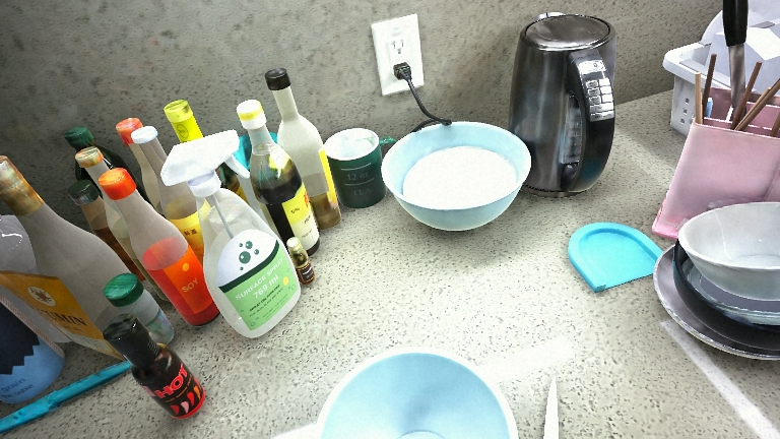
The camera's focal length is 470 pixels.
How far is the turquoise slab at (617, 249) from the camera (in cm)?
65.9
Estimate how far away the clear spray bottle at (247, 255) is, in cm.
56.5
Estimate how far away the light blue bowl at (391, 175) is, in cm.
66.6
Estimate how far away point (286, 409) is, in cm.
54.8
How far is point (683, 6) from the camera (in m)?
0.821
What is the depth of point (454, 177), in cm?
77.6
